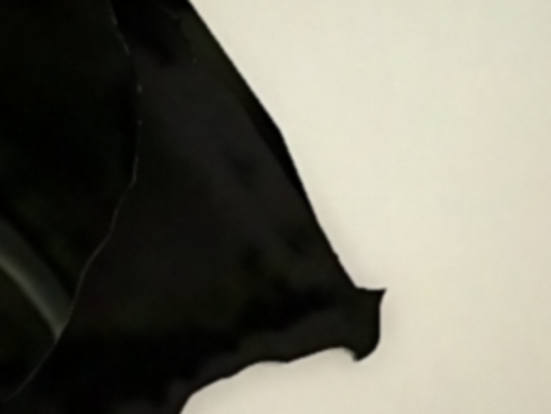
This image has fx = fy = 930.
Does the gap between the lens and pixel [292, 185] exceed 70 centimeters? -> no
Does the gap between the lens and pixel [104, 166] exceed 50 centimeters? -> no
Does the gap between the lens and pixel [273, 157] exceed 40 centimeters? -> no
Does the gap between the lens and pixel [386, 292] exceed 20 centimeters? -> yes
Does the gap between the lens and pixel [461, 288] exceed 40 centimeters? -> no
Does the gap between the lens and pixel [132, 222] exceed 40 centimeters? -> no
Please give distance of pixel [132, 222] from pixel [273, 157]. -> That's roughly 4.8 centimeters.
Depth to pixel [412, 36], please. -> Maybe 31.5 centimeters.
